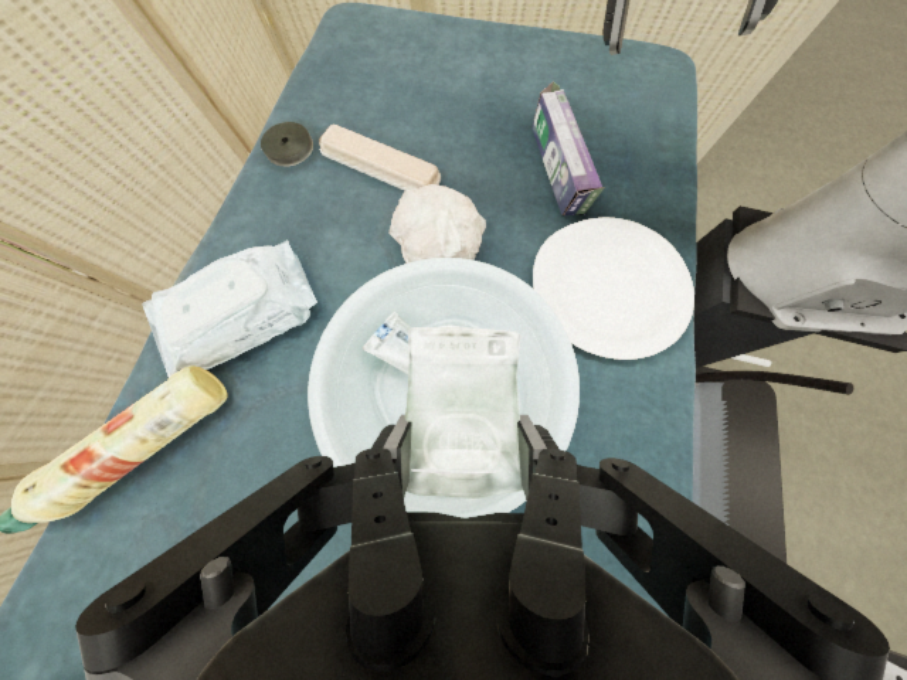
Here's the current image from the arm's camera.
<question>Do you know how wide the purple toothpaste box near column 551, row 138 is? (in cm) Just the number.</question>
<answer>6.6</answer>
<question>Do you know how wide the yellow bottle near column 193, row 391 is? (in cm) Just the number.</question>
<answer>5.6</answer>
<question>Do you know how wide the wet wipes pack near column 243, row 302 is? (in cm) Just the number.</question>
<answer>11.0</answer>
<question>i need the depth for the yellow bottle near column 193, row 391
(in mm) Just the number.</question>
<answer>342</answer>
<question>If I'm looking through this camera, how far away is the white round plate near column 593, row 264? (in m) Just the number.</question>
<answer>0.439</answer>
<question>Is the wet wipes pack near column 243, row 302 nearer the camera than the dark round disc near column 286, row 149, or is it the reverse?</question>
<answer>wet wipes pack</answer>
